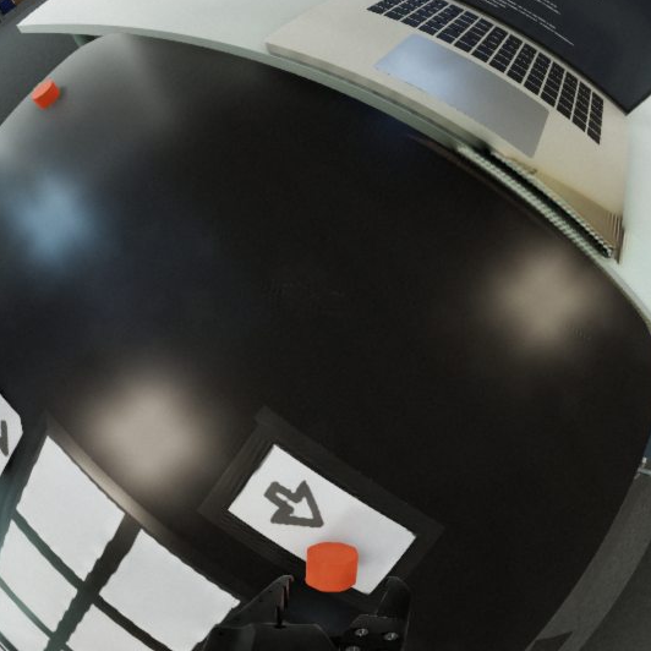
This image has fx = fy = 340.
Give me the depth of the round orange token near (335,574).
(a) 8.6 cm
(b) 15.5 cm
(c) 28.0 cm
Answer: (b)
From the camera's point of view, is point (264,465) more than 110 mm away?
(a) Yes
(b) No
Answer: (a)
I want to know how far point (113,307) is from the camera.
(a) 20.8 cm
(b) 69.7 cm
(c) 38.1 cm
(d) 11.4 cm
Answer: (a)
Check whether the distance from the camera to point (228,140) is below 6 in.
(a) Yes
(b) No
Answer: (b)
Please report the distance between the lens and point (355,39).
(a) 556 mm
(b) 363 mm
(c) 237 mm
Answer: (c)
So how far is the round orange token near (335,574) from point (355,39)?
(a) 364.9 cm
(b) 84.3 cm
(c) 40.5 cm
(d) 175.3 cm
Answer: (c)
